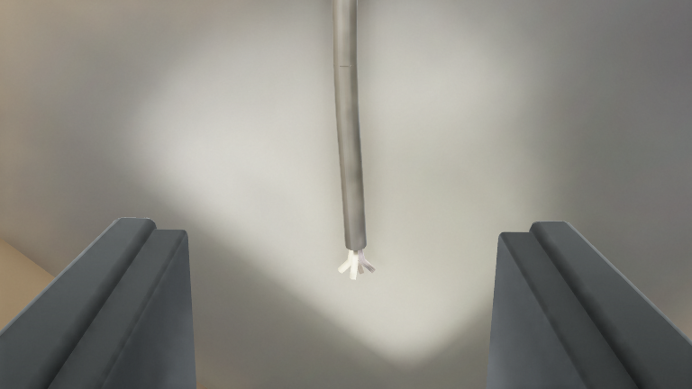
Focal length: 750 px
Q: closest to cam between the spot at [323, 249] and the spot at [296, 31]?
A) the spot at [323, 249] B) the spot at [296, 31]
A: B) the spot at [296, 31]
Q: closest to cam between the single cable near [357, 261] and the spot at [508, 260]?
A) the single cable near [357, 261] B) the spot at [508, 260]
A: B) the spot at [508, 260]
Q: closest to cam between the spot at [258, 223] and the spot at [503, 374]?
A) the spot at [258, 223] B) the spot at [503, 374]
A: B) the spot at [503, 374]
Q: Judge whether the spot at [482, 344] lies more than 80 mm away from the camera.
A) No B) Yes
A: B) Yes
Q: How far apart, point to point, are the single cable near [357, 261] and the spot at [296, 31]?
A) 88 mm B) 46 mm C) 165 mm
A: B) 46 mm
